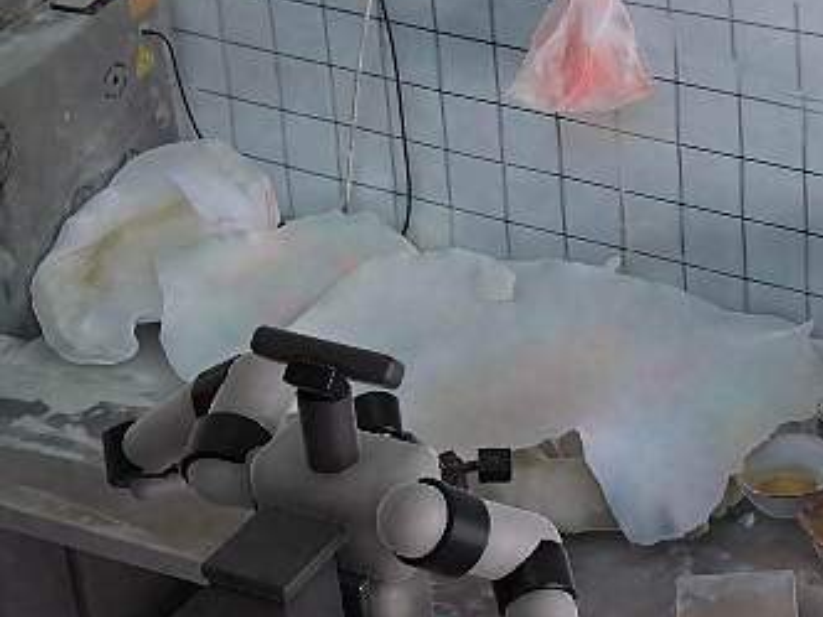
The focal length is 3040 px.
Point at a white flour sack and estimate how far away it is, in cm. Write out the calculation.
Pixel: (107, 268)
Endpoints: (44, 334), (245, 158)
Size in the image = √((245 − 44)² + (334 − 158)²) = 267 px
Real size ≈ 40.7 cm
Distance from the camera = focal length × real size / size in the image = 3040 × 40.7 / 267 = 463.4 cm
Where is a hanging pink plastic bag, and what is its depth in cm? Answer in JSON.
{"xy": [591, 18], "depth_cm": 420.6}
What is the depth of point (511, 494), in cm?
401.3
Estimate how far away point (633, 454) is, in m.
3.957
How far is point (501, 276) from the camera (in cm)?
437.7
